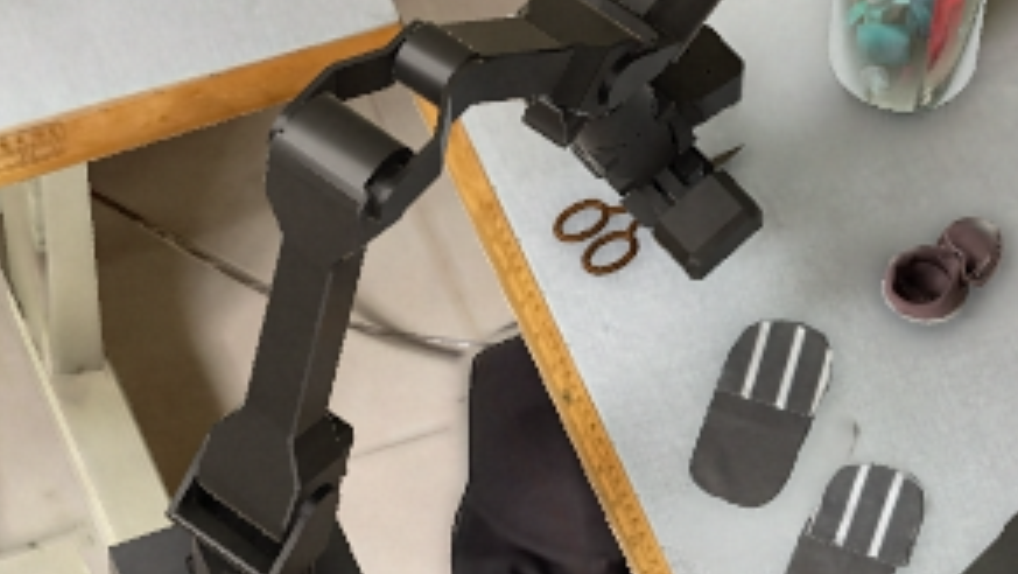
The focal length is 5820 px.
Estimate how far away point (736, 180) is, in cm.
377.2
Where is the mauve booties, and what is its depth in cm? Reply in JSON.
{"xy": [925, 267], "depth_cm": 373.7}
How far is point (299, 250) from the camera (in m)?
3.346
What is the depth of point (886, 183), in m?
3.777
